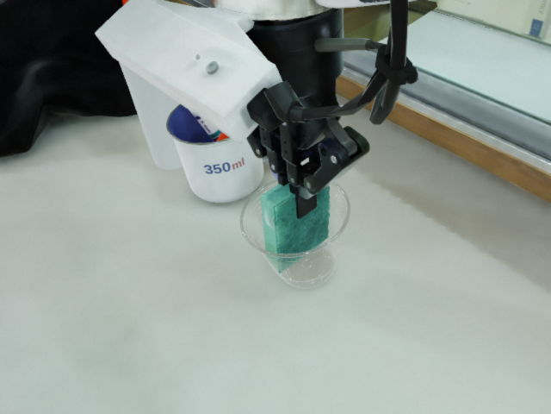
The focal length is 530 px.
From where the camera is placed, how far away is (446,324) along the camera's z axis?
44.5 centimetres

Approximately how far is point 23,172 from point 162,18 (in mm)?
461

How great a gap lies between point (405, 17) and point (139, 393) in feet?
1.249

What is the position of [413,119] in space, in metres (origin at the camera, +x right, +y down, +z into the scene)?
(0.130, -0.082, 0.500)

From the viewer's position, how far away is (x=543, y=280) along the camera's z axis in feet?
1.522

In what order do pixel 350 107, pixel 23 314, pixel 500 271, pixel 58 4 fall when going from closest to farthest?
pixel 350 107 → pixel 500 271 → pixel 23 314 → pixel 58 4

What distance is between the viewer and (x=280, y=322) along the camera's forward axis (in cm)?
46.7

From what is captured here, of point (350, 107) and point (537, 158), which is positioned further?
point (537, 158)

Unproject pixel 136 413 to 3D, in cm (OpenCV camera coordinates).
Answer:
(-11.0, 16.3, 42.2)

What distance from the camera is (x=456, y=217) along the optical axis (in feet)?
1.739

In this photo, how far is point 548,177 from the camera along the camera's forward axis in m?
0.410

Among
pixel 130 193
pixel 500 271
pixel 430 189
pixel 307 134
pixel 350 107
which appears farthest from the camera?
pixel 130 193

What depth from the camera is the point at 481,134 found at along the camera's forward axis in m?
0.445

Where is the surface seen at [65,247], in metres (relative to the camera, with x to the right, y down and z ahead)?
(-0.225, 0.044, 0.569)

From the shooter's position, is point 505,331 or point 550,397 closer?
point 550,397

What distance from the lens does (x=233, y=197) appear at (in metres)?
0.579

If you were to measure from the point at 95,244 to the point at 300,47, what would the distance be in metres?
0.354

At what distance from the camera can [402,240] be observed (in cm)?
51.8

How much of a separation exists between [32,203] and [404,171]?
0.434m

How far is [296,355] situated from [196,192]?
229mm

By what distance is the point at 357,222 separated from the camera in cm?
54.2

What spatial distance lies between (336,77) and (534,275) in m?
0.270

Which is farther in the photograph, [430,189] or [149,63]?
[430,189]
